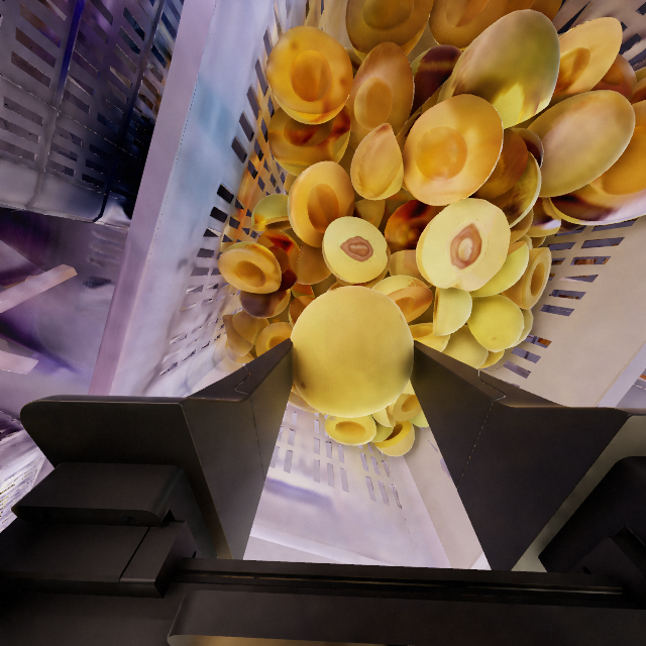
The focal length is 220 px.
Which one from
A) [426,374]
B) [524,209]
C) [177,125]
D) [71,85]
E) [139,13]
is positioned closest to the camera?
[426,374]

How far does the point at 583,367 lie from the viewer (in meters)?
0.186

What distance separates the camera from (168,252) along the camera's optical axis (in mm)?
147

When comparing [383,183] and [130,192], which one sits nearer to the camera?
[383,183]

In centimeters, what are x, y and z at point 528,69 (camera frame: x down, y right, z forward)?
(-15.3, 12.4, 13.3)

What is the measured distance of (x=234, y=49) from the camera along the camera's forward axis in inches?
5.11

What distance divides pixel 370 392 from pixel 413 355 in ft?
0.086

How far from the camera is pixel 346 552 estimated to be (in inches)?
7.59

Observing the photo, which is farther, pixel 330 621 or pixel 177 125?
pixel 177 125

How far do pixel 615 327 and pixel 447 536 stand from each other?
0.248m

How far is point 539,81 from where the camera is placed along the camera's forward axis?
0.137 metres

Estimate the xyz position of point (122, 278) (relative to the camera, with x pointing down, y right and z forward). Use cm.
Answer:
(-2.7, -12.1, 13.4)

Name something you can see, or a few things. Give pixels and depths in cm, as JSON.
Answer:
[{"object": "pitted peach", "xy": [455, 166], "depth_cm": 15.5}]

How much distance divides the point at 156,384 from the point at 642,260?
0.430 meters

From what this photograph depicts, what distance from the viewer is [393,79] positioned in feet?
0.521

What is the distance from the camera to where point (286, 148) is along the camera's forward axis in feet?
0.627

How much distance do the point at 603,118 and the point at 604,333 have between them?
0.157 meters

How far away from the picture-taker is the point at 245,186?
0.702 ft
